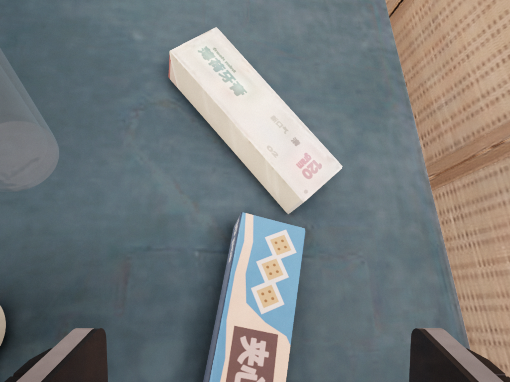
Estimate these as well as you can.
Prompt: Need depth of the white toothpaste box near column 251, row 127 from the camera. Measure in mm.
Response: 298

Prompt: Does a 50 mm opening suffice to grasp the white toothpaste box near column 251, row 127 across its width? True or false?
Response: False

Prompt: What does the white toothpaste box near column 251, row 127 measure lengthwise in mm?
Response: 186

